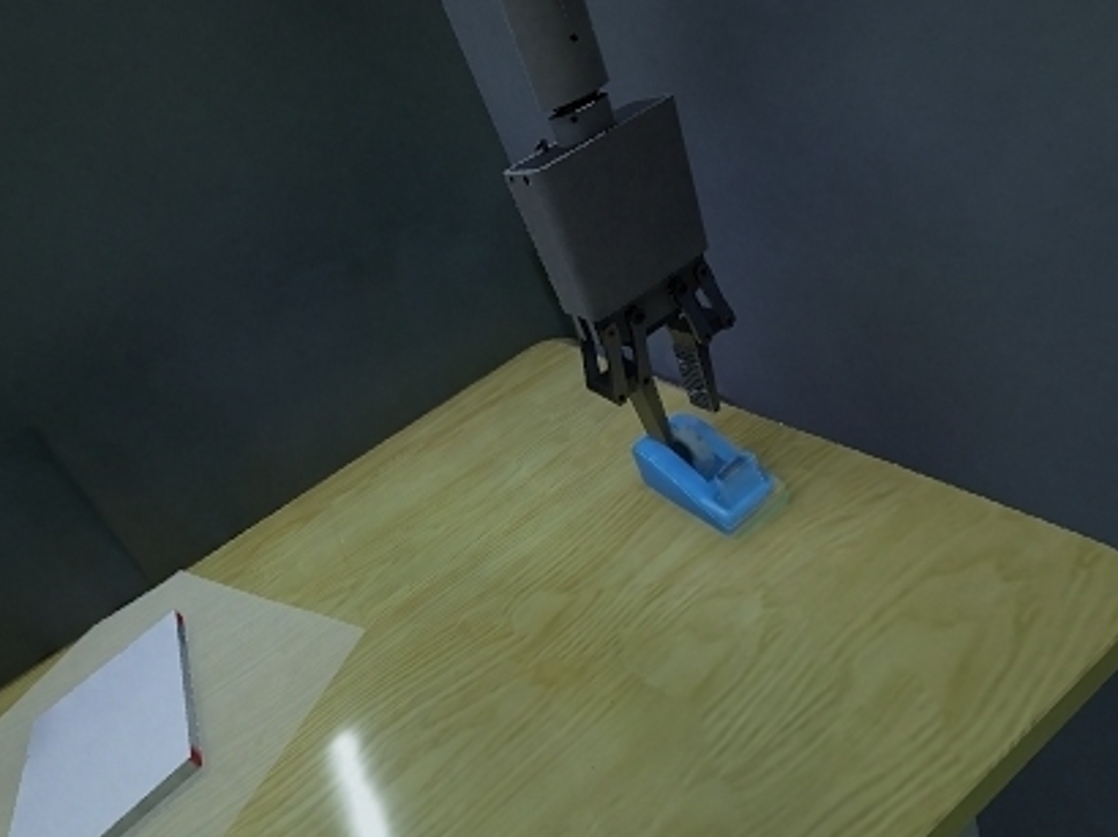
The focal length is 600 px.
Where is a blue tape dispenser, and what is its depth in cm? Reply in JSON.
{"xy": [745, 483], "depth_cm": 40.5}
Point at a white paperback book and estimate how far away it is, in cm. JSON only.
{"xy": [121, 764], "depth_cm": 45.6}
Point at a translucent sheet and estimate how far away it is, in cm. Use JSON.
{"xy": [238, 682], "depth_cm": 49.7}
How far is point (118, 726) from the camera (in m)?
0.495
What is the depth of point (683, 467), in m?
0.438
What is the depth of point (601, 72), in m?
0.307
